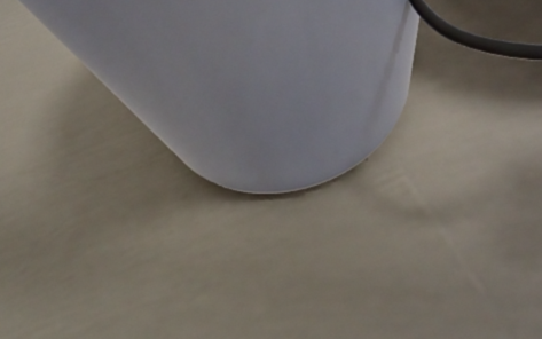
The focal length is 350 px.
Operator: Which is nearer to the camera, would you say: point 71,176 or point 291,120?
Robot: point 291,120
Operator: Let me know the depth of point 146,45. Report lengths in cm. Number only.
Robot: 11.9
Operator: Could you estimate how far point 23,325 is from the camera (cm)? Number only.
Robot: 23.2
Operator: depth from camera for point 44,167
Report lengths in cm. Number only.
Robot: 30.4
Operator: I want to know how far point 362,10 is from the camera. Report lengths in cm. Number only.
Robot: 12.2
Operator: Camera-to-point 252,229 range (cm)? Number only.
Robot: 22.1
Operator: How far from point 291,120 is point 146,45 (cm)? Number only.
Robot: 6.8
